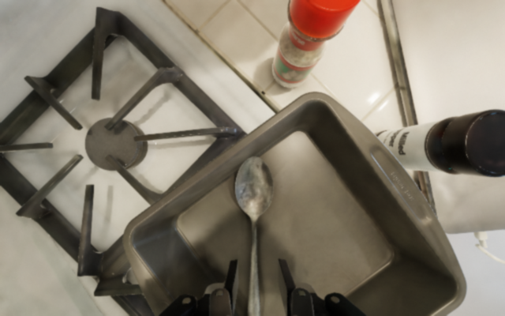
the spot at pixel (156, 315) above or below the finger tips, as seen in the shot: below
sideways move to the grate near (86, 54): 8.6in left
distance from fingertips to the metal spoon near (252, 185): 3.1in
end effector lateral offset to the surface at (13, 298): 12.3in left
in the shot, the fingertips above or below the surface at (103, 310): above
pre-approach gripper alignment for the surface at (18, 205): 12.1in left, then 1.5in up
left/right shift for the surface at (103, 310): 7.8in left
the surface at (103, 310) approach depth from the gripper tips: 3.0in
